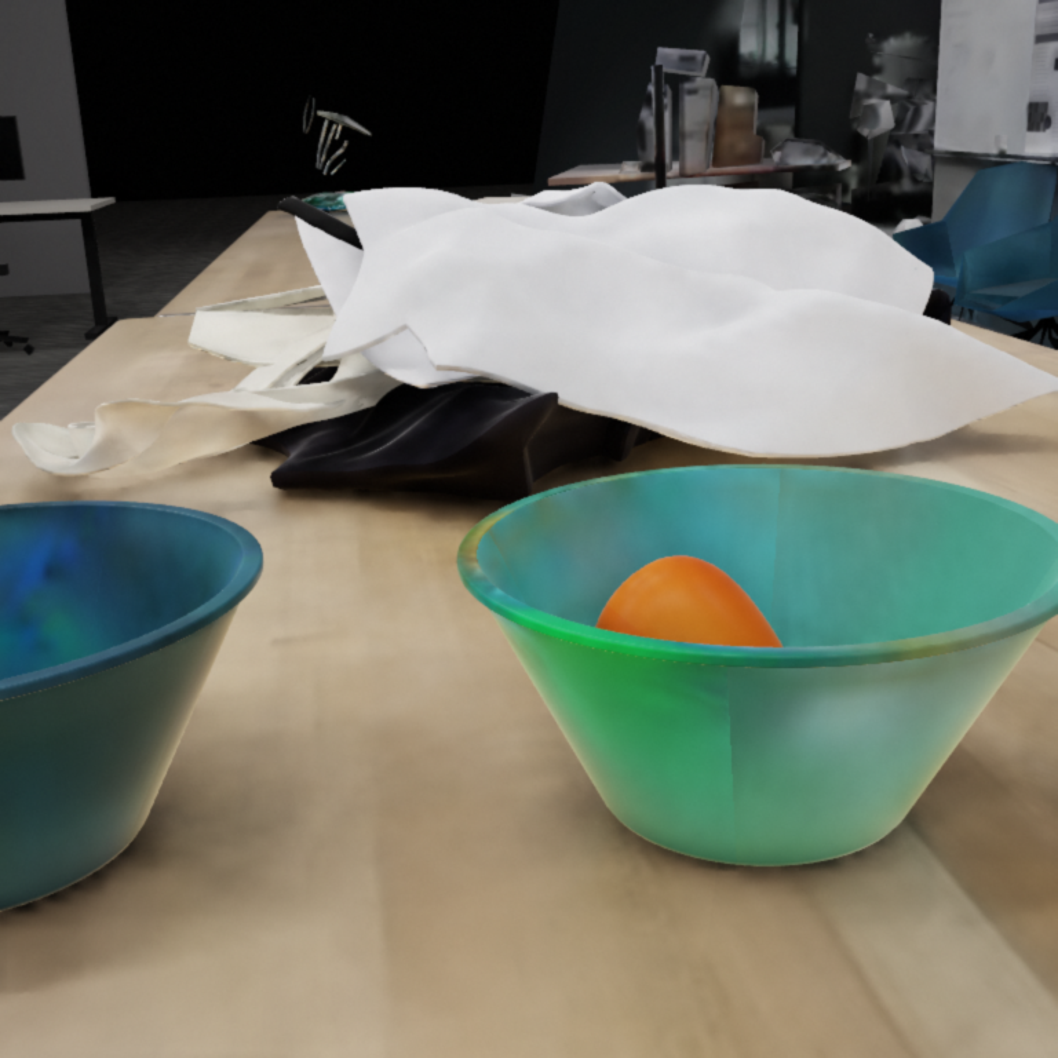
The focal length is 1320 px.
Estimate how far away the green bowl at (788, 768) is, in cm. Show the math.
Physical size ≈ 8.6 cm
Edge pixels: (522, 665), (1015, 665)
Size in pixels = 1015 - 522 = 493 px
Distance = focal length * physical size / size in pixels = 1320 * 8.6 / 493 = 23.0 cm
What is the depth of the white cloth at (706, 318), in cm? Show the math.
Physical size ≈ 28.0 cm
Edge pixels: (326, 295), (968, 335)
Size in pixels = sqrt((968 - 326)^2 + (335 - 295)^2) = 643 px
Distance = focal length * physical size / size in pixels = 1320 * 28.0 / 643 = 57.5 cm
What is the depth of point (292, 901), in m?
0.247
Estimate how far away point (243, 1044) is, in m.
0.208
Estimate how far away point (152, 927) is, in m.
0.240
